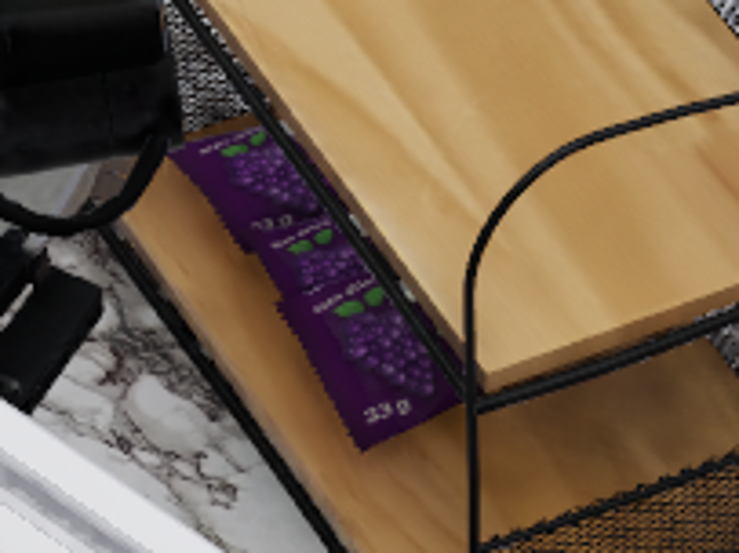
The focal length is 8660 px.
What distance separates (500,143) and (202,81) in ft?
0.946

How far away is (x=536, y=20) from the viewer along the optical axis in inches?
113.87

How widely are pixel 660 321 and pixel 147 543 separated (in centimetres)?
122.3

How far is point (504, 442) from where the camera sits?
296.5 cm

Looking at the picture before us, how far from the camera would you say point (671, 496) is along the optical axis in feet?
9.667

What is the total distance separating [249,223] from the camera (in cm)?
302.4

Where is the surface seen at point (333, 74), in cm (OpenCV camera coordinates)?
(-1.2, -6.7, 287.3)

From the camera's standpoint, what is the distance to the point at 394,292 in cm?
281.2

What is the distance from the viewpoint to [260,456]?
2.985m

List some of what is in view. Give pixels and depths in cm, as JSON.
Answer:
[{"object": "shelf", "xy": [456, 78], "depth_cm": 287.2}]

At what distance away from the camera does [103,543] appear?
1593mm

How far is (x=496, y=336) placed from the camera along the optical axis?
9.141ft

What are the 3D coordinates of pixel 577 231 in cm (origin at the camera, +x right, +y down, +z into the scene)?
(6.8, -1.5, 282.1)

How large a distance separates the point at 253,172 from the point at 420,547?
17.9 centimetres

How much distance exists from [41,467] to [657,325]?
121.1 cm
